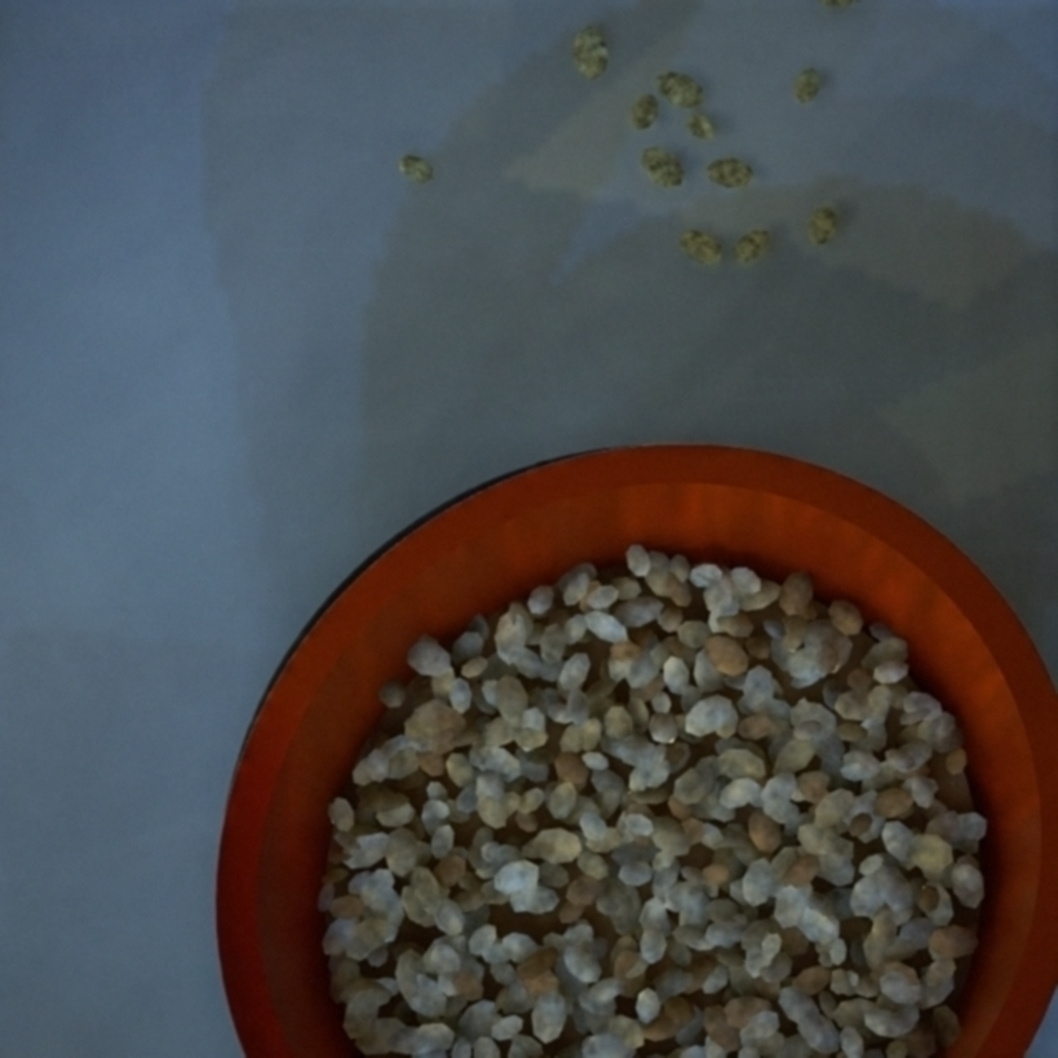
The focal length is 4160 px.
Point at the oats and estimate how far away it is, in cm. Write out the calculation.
Location: (685, 725)
Opposite edges: (329, 801), (972, 801)
Apparent span = 972 - 329 = 643 px
True span ≈ 8.9 cm
Distance = focal length * true span / apparent span = 4160 * 8.9 / 643 = 57.6 cm
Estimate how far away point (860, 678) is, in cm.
57.5
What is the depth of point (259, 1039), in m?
0.55
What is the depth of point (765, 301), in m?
0.64
